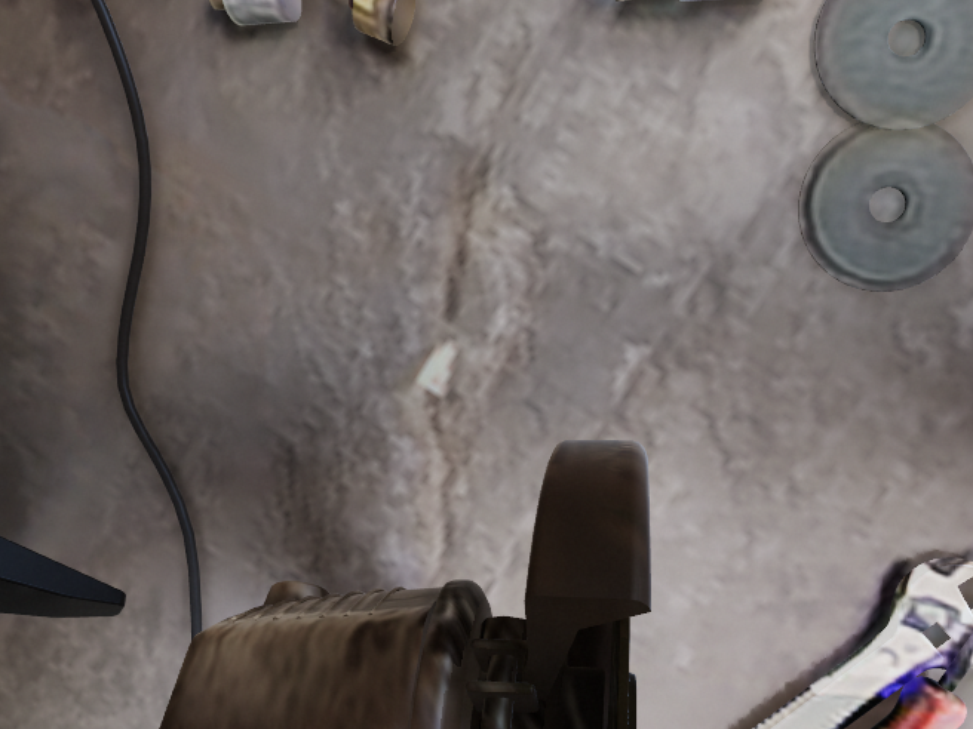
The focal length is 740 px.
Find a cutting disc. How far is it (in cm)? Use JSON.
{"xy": [874, 163], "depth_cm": 34.2}
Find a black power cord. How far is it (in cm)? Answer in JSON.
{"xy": [138, 117], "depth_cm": 35.7}
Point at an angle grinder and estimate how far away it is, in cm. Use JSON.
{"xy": [380, 714], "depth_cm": 12.5}
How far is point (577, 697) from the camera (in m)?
0.14
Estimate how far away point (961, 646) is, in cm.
35.5
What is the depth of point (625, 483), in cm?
12.0
